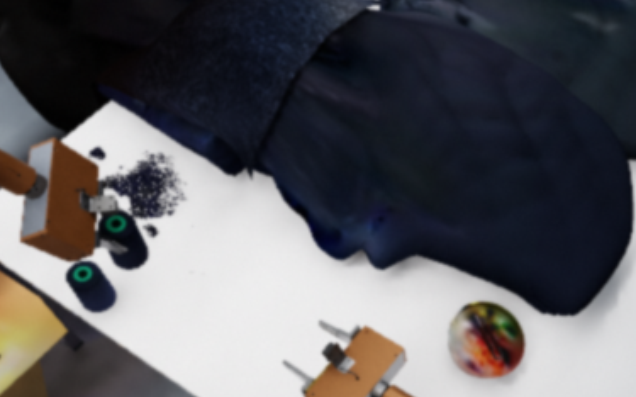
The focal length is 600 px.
Query: For this image, determine the depth of the black thread cone located at (x=111, y=224).
A: 0.7m B: 1.0m
Result: B
Query: what's the real distance the black thread cone located at (x=111, y=224) to pixel (x=126, y=60)
A: 0.5m B: 0.3m
Result: A
Query: Distance of the dark navy garment located at (x=256, y=56) from the lens?
A: 1.7m B: 1.2m
Result: B
Query: Work out how far pixel (x=277, y=114) is from the camera's viewpoint.
A: 1.3m B: 2.0m C: 3.2m
Result: A
Query: What's the z-distance of pixel (x=321, y=160) from the camera?
A: 1.3m B: 0.7m C: 0.3m D: 0.4m
Result: A
Query: Distance of pixel (x=312, y=367) from camera < 0.9m?
A: No B: Yes
Result: A
Query: Which is nearest the camera out of pixel (x=475, y=109) and pixel (x=24, y=92)?
A: pixel (x=24, y=92) B: pixel (x=475, y=109)
Result: B
